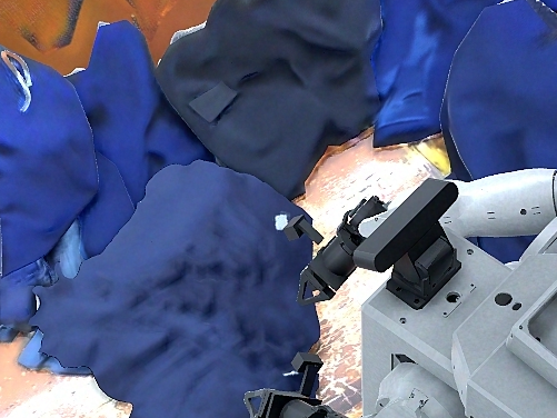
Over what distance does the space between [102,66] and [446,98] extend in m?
0.637

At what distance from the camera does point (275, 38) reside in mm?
4690

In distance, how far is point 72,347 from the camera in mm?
4400

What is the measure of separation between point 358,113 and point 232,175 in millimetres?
278

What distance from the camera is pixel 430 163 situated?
15.256ft

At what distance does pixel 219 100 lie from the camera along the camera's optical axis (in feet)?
15.151

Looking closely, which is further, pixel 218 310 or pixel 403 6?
pixel 403 6

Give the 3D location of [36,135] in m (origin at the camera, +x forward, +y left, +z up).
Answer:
(4.497, 0.431, 0.131)

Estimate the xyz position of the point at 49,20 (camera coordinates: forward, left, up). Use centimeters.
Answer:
(488.2, 44.2, 36.4)

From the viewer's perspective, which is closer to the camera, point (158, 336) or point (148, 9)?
point (158, 336)

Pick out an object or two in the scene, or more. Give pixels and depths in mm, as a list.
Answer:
- black garment (321, 12): 4722 mm

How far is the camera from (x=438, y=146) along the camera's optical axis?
4.668m

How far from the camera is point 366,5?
475.9cm

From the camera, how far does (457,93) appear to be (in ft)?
15.188

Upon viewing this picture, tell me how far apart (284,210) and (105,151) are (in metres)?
0.344

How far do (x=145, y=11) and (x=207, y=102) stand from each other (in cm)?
35.5

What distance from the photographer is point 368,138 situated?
4.689 metres
